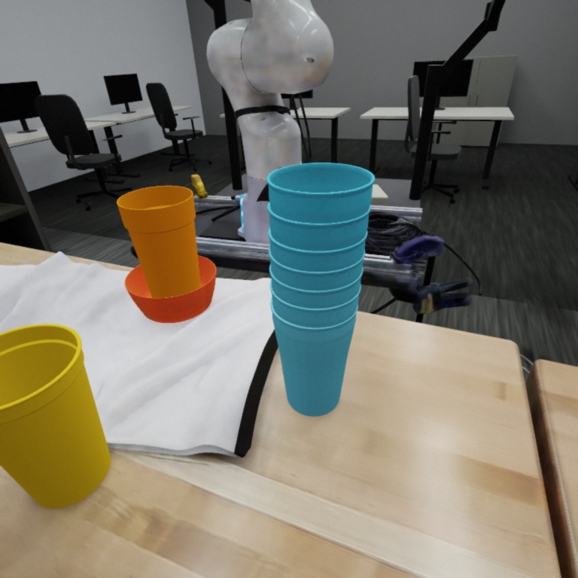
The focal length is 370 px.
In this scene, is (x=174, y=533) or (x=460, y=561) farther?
(x=174, y=533)

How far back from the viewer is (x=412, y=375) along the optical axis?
40.5 cm

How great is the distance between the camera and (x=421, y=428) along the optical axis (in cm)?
34.9

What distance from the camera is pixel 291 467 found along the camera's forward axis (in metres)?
0.320

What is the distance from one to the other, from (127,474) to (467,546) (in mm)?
270

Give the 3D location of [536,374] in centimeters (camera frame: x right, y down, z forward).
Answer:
(26.8, 9.2, 40.5)

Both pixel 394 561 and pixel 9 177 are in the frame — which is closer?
pixel 394 561

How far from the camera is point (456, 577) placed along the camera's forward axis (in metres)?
0.250

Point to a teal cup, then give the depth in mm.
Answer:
(304, 299), 278 mm

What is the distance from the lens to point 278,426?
1.166 feet

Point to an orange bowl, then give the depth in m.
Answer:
[184, 311], 0.480 m

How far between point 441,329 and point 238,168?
827 millimetres

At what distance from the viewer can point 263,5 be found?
546 mm

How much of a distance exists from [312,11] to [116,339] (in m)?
0.543

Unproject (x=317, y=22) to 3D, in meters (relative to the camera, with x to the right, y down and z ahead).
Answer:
(0.041, -0.386, 0.544)

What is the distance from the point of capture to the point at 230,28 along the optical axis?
2.031 feet

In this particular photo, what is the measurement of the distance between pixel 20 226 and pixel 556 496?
83.94 inches

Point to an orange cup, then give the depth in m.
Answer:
[154, 213], 0.420 m

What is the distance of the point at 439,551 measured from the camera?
26.3cm

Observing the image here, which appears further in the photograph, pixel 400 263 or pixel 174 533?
pixel 400 263
